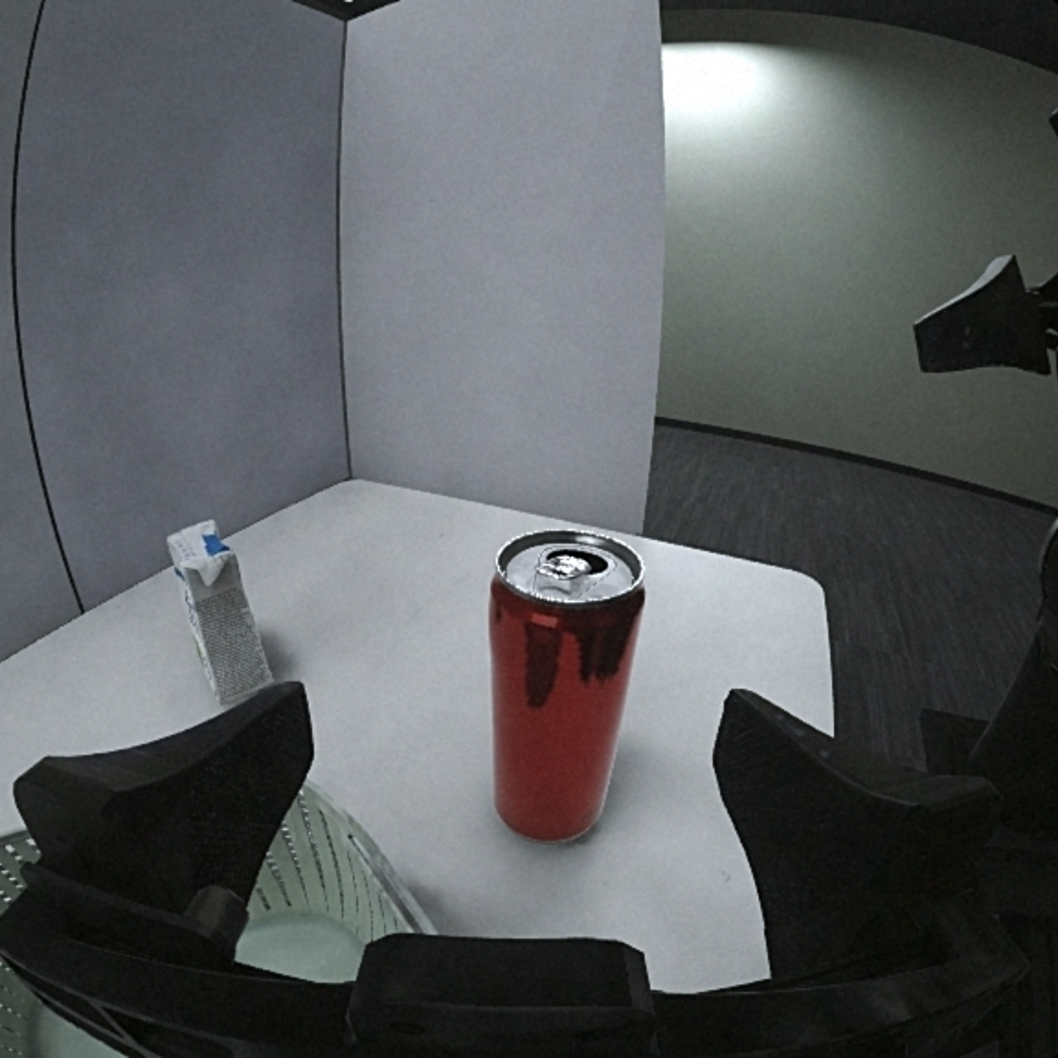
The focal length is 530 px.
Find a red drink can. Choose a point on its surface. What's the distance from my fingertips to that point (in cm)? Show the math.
Where the fingertips would meet: at (514, 727), depth ≈ 12.0 cm
Red drink can: at (537, 610), depth ≈ 17.0 cm
Forward = object depth - fingertip depth = 17.0 - 12.0 = 5.0 cm
Right of the fingertips ≈ 0.9 cm
Down from the fingertips ≈ -2.1 cm
Distance = √(forward² + right² + down²) = √(5.0² + 0.9² + (-2.1)²) = 5.5 cm
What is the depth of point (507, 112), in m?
0.428
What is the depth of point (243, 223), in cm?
45.2
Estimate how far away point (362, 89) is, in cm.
47.8
